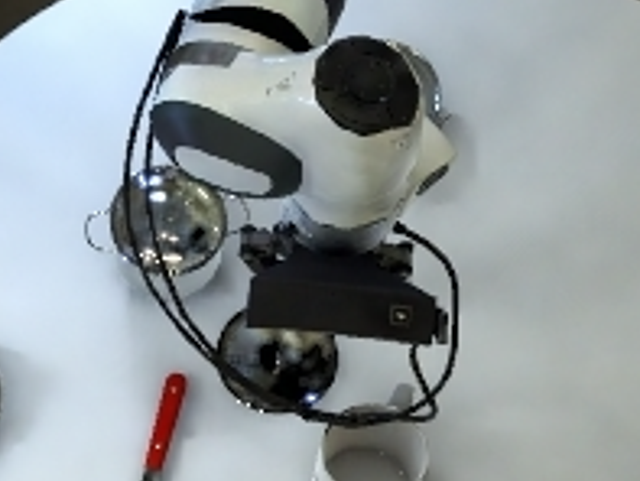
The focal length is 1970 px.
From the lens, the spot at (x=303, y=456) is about 1.6 m away.
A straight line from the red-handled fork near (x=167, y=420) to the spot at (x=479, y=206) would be 0.3 m long.
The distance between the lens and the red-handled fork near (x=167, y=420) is 1.6 m.
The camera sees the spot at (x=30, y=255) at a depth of 1.7 m.
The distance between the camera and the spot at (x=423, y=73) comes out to 1.7 m.
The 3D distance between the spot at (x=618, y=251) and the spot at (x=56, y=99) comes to 0.5 m.
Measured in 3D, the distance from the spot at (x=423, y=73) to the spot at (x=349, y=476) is 0.4 m.
